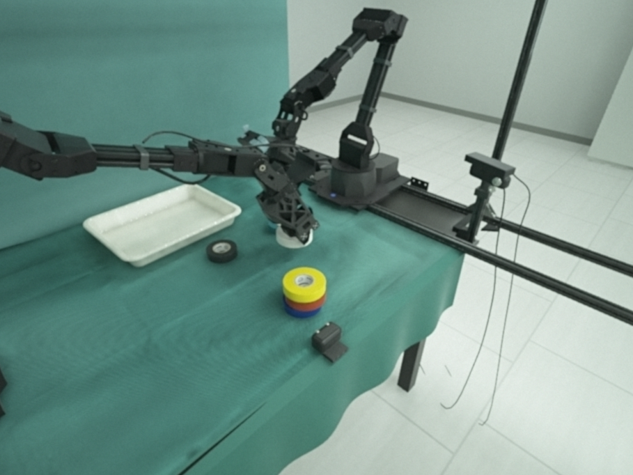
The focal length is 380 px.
Where along the depth axis is the black tape seen at x=210, y=253, counting from the camera in centimeters? Leave out the unit.
Answer:
82.7
I'd like to know how much farther the point at x=456, y=361 is than the white container seen at x=136, y=226 from where the camera is. (Unit: centimeters) Leave out the unit.
Answer:
56.6
I need the actual distance from the yellow tape seen at x=310, y=276 to the point at x=207, y=328, not the on-screen one. (Unit: centimeters) Leave out the unit.
Answer:
20.2
